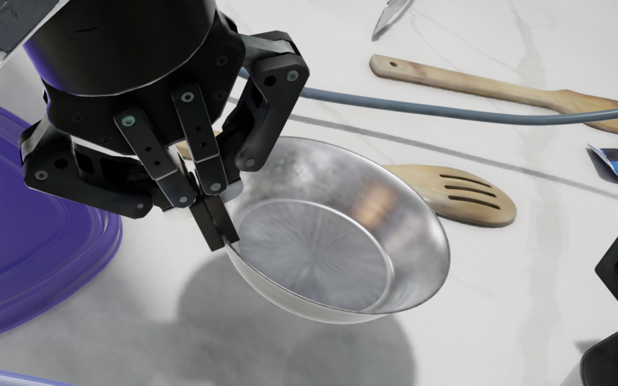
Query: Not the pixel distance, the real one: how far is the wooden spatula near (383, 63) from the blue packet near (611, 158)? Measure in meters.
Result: approximately 0.211 m
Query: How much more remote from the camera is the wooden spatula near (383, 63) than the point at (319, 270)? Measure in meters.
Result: approximately 0.303 m
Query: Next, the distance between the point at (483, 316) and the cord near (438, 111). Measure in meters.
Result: approximately 0.180 m
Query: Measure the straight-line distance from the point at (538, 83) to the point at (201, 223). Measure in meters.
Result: approximately 0.550 m
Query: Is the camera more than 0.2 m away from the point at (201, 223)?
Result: yes
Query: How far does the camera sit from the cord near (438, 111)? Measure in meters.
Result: approximately 0.702 m
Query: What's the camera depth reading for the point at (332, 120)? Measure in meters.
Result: approximately 0.705 m
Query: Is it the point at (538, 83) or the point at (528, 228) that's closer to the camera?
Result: the point at (528, 228)
